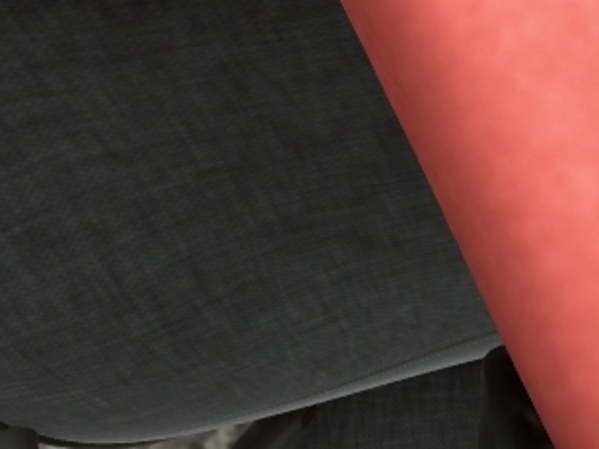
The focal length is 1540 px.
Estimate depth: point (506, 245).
Close to 11.1 centimetres.

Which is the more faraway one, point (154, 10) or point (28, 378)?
Point (28, 378).

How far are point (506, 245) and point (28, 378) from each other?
I'd say 28.0 centimetres.

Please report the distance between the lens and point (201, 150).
30.4 centimetres or so.

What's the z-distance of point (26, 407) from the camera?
I'd say 39.5 centimetres.

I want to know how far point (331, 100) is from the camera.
I'd estimate 28.8 centimetres.

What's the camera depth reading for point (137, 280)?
The depth is 34.6 centimetres.

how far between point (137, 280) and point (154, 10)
My estimate is 10.8 centimetres.

